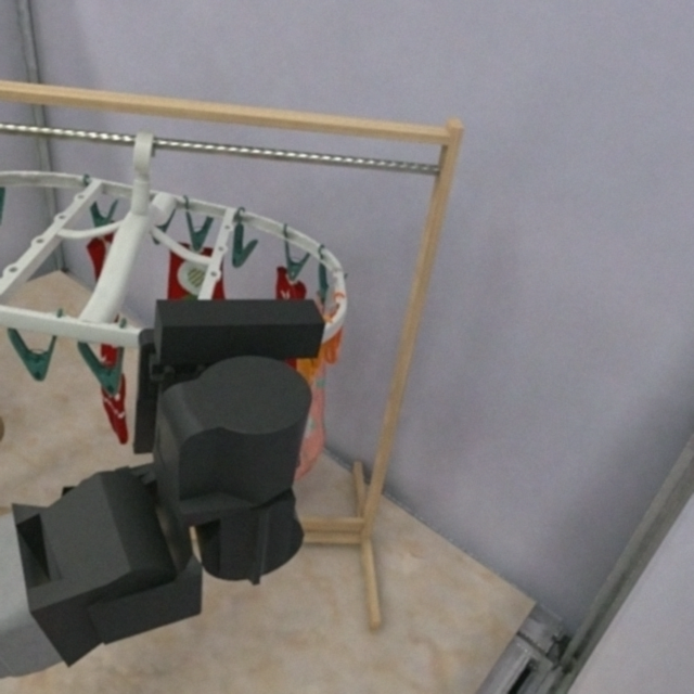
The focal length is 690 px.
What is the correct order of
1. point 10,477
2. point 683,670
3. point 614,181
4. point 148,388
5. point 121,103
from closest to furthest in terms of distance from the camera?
point 683,670
point 148,388
point 121,103
point 614,181
point 10,477

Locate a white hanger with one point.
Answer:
(118,262)

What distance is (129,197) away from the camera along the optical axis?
799 millimetres

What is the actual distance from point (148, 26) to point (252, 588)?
0.800 metres

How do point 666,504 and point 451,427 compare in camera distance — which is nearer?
point 666,504

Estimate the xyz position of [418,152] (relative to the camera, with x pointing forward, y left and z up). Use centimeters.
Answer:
(79.0, -8.1, 22.1)

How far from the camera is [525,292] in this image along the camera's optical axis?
77.2 centimetres

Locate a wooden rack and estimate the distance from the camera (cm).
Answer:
[352,526], 95.8 cm

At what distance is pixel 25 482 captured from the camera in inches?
39.27

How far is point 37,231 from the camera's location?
1.425 meters

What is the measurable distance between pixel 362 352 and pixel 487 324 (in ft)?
0.717

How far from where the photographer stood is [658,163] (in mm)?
628

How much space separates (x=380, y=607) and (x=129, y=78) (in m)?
0.865

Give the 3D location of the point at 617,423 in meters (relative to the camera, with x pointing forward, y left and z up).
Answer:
(0.763, -0.297, -0.084)

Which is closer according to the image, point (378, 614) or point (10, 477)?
point (378, 614)

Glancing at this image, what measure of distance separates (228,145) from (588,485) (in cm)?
55.8

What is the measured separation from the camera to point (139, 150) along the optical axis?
23.60 inches

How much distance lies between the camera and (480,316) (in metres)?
0.825

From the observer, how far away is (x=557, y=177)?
0.695m
